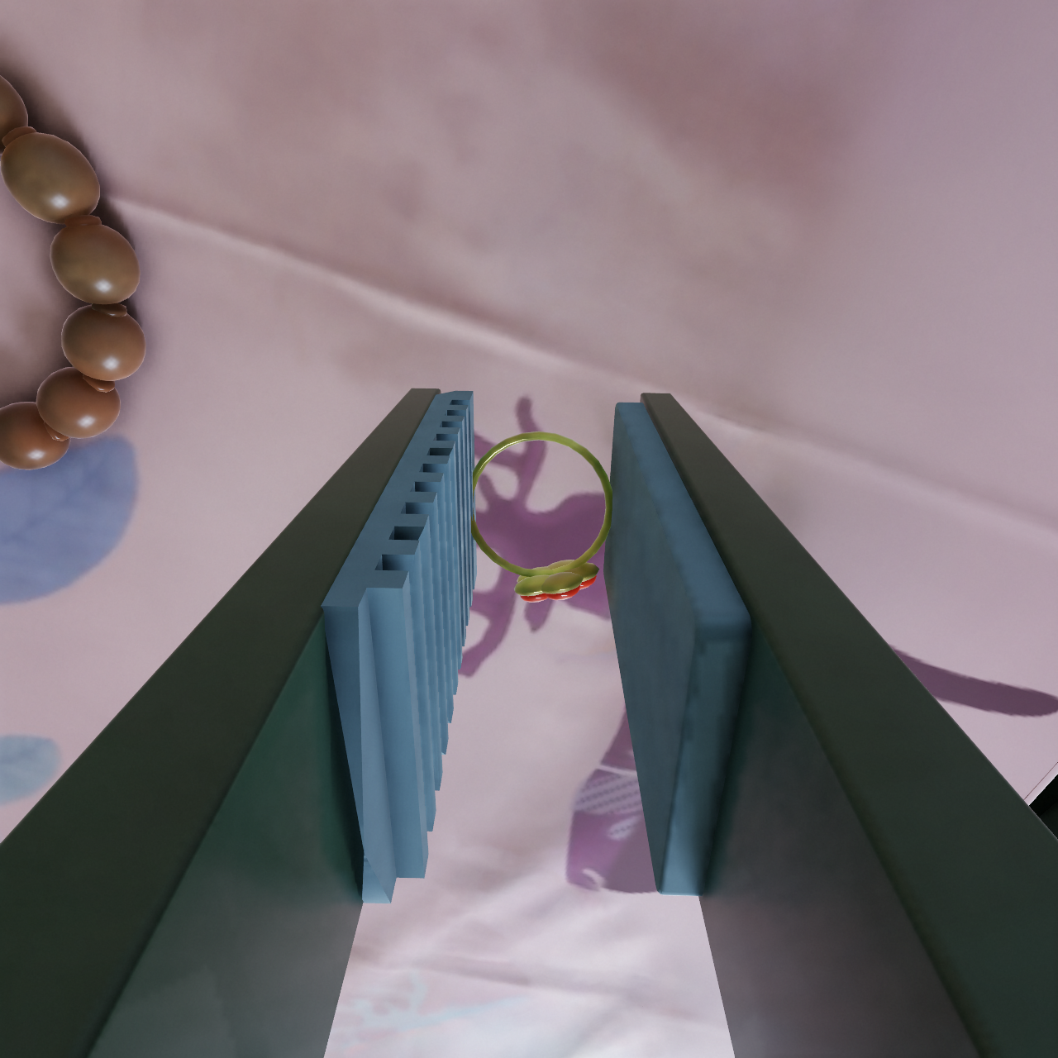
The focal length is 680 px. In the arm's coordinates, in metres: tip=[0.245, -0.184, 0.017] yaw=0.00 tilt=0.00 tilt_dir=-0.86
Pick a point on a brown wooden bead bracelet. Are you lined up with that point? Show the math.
Brown wooden bead bracelet: pixel (55, 186)
Spot straight below the gripper: (539, 349)
Gap right in the image: about -0.096 m
Gap up in the image: about 0.033 m
Image right, in the arm's axes = (cos(yaw), sin(yaw)) = (cos(0.00), sin(0.00)) = (1.000, 0.000)
Image up, in the arm's axes = (-sin(yaw), cos(yaw)) = (0.000, 1.000)
Move = gap right * image right + gap up * image up = -0.096 * (1.000, 0.000) + 0.033 * (0.000, 1.000) = (-0.096, 0.033) m
Target = tip + move = (0.245, -0.184) + (-0.096, 0.033) = (0.149, -0.151) m
Distance to move = sqrt((-0.096)^2 + 0.033^2) = 0.102 m
Lined up (within 0.02 m)? 0.102 >= 0.02, so no
